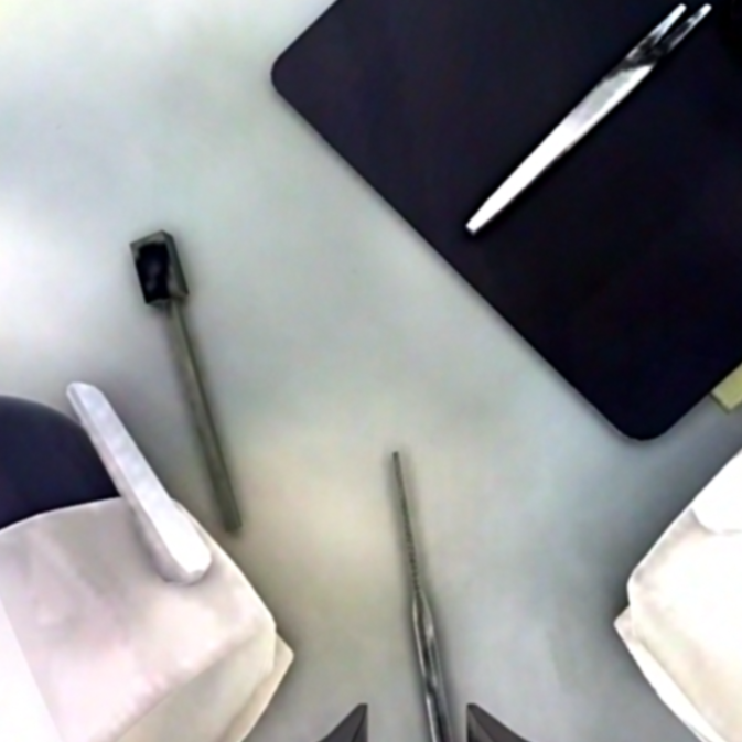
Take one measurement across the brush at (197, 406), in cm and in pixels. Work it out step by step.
Physical size ≈ 16.6 cm
Edge pixels: (149, 235), (233, 530)
Size in the image = √((233 − 149)² + (530 − 235)²) = 307 px
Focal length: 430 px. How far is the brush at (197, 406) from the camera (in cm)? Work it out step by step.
Depth = focal length × physical size ÷ size in the image = 430 × 16.6 ÷ 307 = 23.3 cm
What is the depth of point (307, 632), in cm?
21.8
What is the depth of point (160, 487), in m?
0.183
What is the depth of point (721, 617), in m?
0.113
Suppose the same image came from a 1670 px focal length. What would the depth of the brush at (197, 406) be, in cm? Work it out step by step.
Depth = focal length × physical size ÷ size in the image = 1670 × 16.6 ÷ 307 = 90.3 cm
